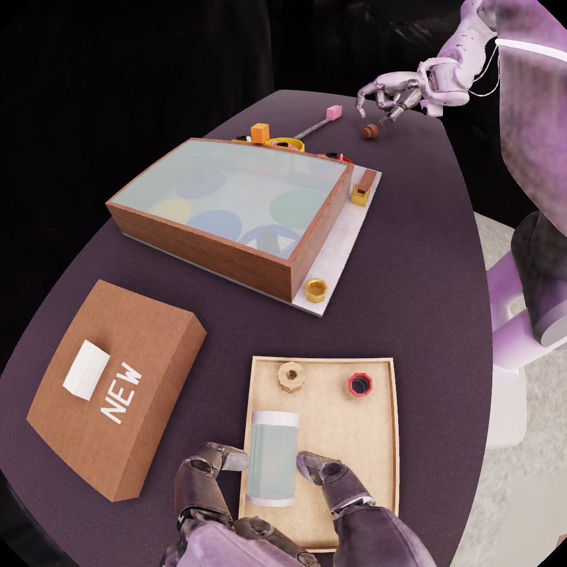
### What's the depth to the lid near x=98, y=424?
About 15.3 centimetres.

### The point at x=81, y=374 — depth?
The point at x=81, y=374 sits about 15.6 centimetres away.

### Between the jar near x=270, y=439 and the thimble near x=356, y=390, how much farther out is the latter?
Estimated 6.1 centimetres.

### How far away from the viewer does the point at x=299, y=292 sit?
I'd estimate 26.2 centimetres.

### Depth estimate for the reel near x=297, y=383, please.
It's 19.0 centimetres away.

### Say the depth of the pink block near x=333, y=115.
It's about 53.2 centimetres away.

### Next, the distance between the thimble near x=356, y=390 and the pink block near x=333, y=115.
It's about 59.7 centimetres.

